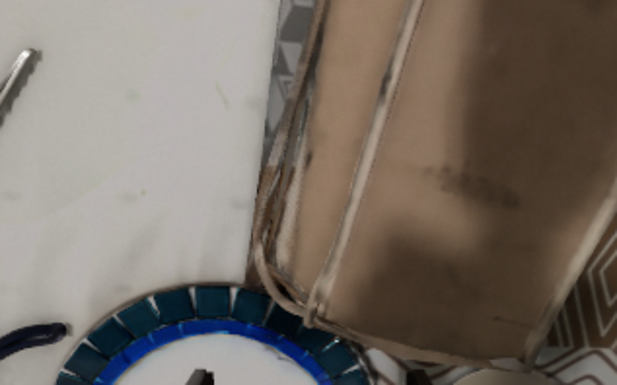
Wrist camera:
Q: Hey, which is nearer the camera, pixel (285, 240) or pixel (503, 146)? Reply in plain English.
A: Pixel (503, 146).
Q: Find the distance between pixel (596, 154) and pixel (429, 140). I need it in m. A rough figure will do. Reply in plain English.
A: Around 0.07 metres.
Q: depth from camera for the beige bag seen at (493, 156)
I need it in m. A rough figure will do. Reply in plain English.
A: Roughly 0.20 metres.
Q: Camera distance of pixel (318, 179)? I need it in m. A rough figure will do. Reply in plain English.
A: Close to 0.23 metres.
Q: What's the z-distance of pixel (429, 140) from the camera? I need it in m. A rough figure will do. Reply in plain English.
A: It's about 0.20 metres away.
